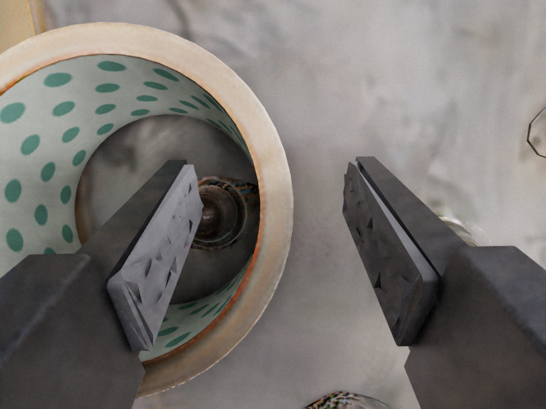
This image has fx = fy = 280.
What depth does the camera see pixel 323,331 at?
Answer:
112 millimeters
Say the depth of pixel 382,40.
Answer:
114 millimeters
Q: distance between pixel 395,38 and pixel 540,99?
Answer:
65 millimeters
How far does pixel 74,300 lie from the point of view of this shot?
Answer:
29 millimeters
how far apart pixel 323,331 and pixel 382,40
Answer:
122 millimeters
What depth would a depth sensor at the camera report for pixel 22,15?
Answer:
116 millimeters
